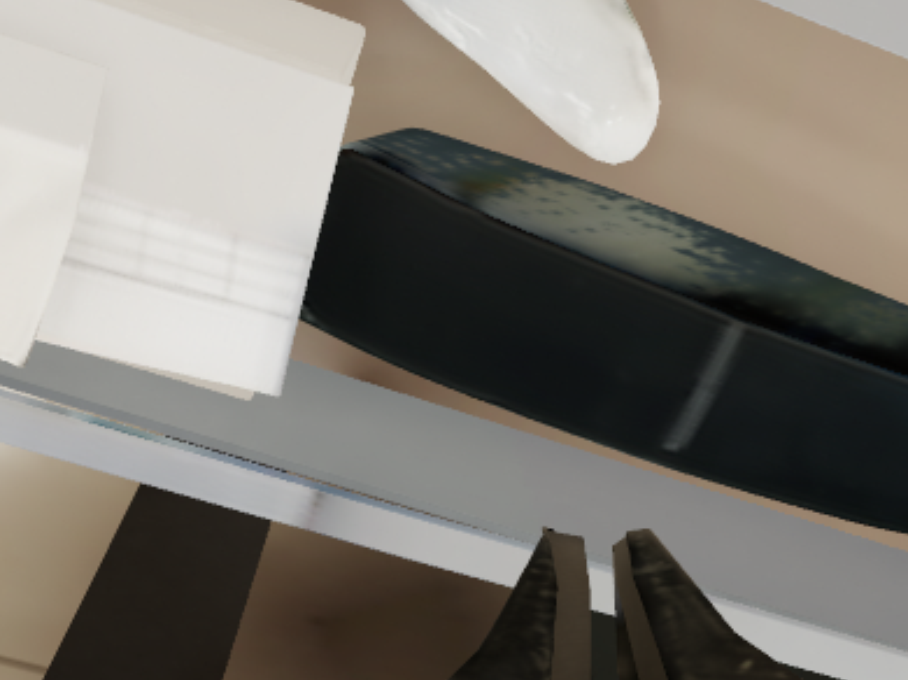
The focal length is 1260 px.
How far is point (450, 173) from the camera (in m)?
0.224
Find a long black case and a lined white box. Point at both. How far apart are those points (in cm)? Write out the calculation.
Long black case: at (685, 380), depth ~ 23.5 cm
Lined white box: at (164, 192), depth ~ 19.7 cm
Offset across the image ~ 9.0 cm
Depth offset = 23.5 - 19.7 = 3.8 cm
Total distance = sqrt(offset across the image**2 + depth offset**2) = sqrt(9.0**2 + 3.8**2) = 9.8 cm
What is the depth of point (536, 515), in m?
0.237
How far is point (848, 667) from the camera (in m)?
0.245
